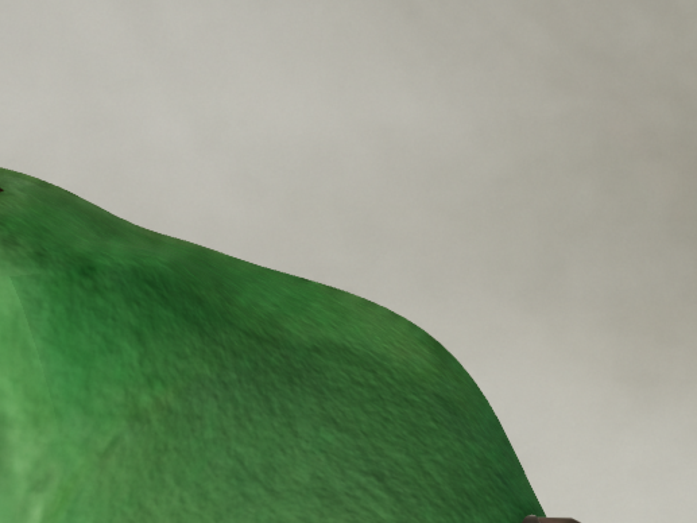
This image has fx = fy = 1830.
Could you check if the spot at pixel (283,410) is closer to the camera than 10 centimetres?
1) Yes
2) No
2) No
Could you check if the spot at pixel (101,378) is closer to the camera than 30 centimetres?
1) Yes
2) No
1) Yes
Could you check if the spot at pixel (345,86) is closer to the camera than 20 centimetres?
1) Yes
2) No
2) No
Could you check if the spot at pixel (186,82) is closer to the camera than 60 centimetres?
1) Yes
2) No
1) Yes
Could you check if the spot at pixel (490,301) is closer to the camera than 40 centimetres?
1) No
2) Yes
2) Yes
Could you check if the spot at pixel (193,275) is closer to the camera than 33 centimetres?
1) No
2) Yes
2) Yes
